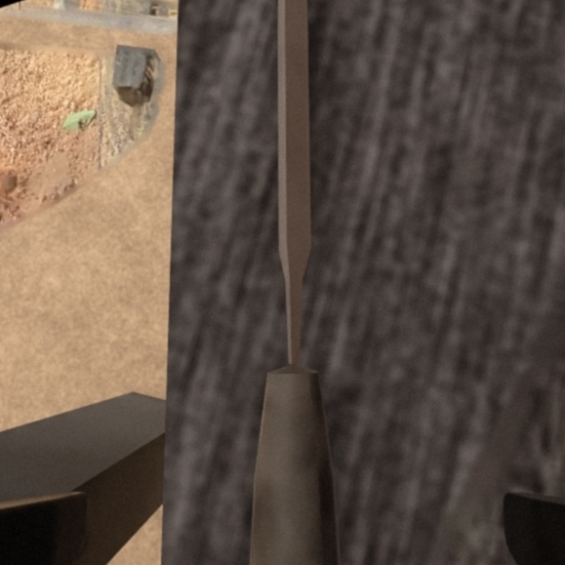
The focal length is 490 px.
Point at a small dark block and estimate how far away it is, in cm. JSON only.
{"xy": [138, 87], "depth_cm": 100.2}
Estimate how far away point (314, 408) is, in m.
0.109
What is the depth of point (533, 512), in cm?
9.0
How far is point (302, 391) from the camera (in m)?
0.109
